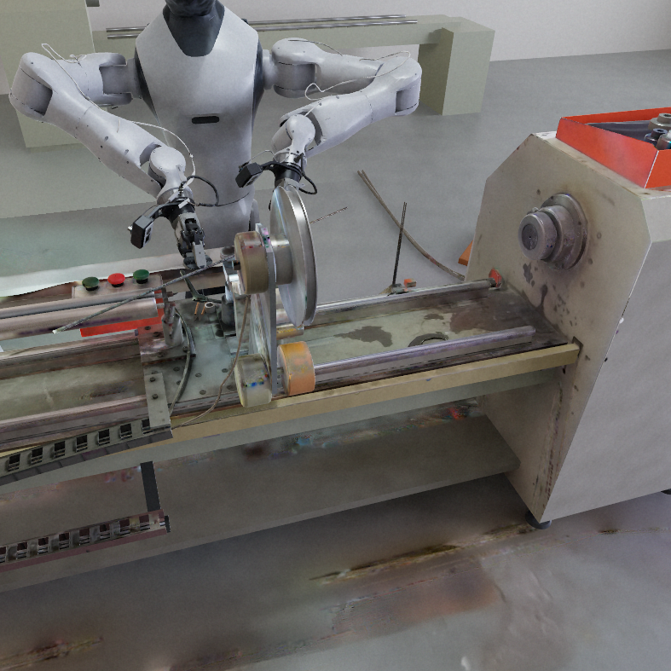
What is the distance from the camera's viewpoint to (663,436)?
186.7 centimetres

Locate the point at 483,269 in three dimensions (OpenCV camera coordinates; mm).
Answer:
(482, -214, 2037)

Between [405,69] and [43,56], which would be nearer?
[43,56]

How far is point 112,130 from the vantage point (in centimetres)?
128.7

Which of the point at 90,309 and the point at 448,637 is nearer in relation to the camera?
the point at 90,309

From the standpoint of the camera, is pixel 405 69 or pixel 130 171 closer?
pixel 130 171

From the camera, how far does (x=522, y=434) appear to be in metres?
1.962

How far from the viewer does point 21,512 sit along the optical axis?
174.5 cm

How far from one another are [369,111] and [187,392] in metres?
0.796

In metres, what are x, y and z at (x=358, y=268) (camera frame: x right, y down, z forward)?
(0.120, -0.352, 3.276)

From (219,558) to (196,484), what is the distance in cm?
23.7

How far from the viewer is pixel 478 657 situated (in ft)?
5.392

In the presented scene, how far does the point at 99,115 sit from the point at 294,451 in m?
1.158

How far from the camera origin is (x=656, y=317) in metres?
1.516

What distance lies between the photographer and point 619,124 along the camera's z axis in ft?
5.371

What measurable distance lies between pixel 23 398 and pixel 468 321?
3.867 ft

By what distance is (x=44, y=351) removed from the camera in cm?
147.4
